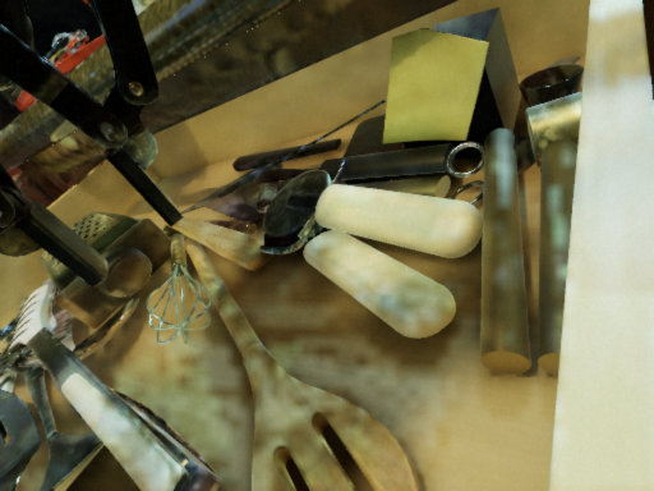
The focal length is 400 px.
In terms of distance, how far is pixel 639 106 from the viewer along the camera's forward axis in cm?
10.8

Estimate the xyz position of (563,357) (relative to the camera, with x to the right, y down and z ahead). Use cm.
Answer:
(4.3, 2.0, 7.1)

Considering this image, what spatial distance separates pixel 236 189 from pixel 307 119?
10.3 cm

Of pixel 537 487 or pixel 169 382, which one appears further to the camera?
pixel 169 382

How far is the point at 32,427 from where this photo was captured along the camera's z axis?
26.9cm

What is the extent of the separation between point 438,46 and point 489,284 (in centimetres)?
13.1

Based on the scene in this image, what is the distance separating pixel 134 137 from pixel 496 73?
0.622 feet

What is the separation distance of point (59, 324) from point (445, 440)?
35.5cm

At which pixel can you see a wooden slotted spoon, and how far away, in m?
[284, 436], 0.157 m

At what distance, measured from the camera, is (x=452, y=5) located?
0.927ft

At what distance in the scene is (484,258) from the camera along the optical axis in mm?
167

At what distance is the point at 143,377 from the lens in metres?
0.257

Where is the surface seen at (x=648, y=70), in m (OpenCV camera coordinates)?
(0.095, -0.051, 0.117)

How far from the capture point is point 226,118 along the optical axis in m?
0.459

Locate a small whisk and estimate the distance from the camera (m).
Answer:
(176,267), 0.302 m

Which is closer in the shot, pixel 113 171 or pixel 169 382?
pixel 169 382

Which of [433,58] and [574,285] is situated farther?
[433,58]

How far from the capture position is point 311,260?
0.235 m

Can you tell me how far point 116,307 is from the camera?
34.9 centimetres
